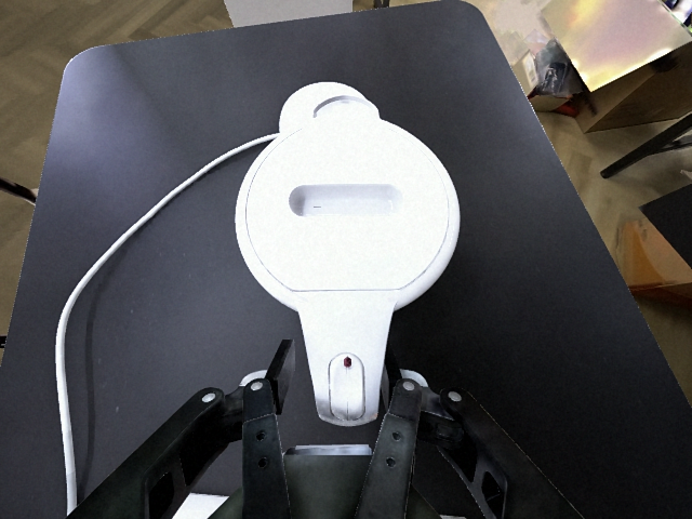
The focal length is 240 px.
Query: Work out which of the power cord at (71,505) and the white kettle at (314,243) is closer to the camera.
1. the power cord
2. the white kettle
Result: 2.
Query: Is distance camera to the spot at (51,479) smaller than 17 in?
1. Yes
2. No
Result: 1.
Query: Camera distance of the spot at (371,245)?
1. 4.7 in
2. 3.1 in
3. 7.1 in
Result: 1.
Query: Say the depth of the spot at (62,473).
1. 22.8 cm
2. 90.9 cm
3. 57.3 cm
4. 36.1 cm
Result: 1.
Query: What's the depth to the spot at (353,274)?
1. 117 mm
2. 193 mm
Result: 1.
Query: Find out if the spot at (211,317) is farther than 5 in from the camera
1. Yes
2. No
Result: 1.
